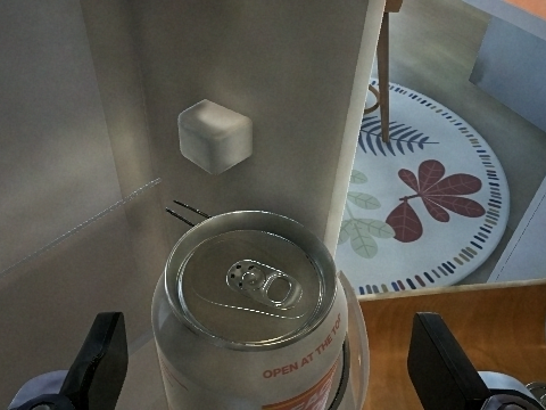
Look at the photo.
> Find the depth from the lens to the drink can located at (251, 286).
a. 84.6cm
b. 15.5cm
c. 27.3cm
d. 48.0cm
b
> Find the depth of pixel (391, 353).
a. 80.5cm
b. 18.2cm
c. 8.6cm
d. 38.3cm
a
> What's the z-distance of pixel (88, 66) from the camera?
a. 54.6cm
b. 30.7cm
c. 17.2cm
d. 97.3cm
c
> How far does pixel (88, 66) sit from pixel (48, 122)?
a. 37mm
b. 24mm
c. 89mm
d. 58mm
b
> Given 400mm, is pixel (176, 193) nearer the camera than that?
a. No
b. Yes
b
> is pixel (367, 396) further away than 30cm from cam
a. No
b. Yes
b
